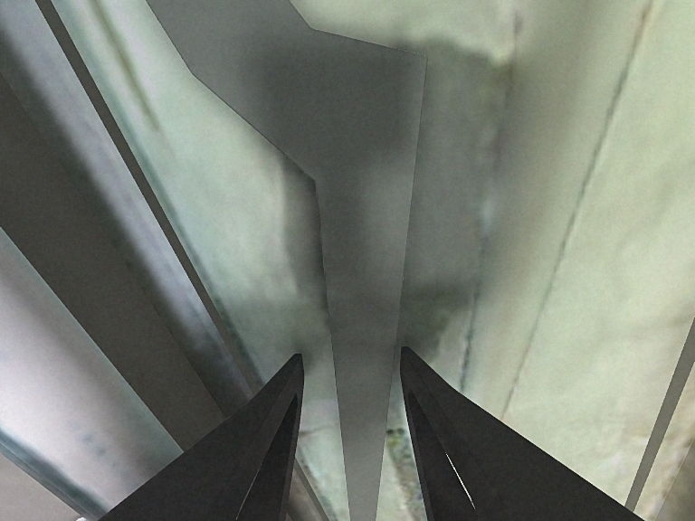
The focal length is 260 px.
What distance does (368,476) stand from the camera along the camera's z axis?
0.450 feet

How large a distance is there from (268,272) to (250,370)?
48 mm

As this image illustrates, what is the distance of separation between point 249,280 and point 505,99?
9.9 centimetres

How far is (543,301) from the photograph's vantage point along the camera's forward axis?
0.341 ft

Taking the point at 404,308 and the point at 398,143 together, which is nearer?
the point at 398,143

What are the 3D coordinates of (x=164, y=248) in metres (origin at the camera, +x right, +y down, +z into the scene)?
(-0.058, -0.004, 0.083)

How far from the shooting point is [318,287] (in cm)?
9.7

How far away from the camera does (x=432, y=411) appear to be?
0.070 metres

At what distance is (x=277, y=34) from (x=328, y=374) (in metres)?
0.117

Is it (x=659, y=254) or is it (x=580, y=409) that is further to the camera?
(x=580, y=409)

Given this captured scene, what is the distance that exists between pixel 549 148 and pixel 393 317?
74 millimetres

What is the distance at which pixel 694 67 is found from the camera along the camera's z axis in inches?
2.91

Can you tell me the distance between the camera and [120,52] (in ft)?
0.221

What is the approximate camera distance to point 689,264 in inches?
3.93

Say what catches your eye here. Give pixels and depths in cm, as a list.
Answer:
- dark hook spanner (303, 108): 6.9 cm

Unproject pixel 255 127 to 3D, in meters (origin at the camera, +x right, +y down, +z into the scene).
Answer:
(-0.025, -0.036, 0.070)

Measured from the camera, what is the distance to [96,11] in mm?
64

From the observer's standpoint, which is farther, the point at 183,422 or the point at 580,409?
the point at 580,409
